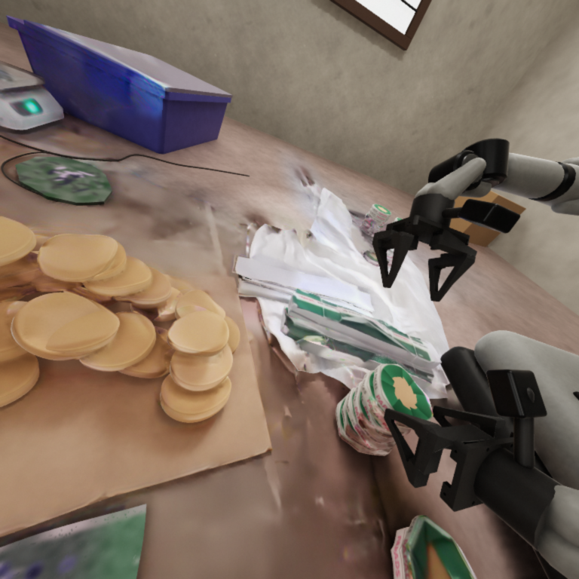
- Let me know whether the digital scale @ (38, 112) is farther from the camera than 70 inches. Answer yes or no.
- No.
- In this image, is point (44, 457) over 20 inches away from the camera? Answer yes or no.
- No.
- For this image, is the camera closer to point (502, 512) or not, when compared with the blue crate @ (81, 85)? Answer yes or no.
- Yes.
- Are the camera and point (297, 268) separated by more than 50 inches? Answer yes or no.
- No.
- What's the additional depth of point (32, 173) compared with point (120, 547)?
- Around 13.3 inches.
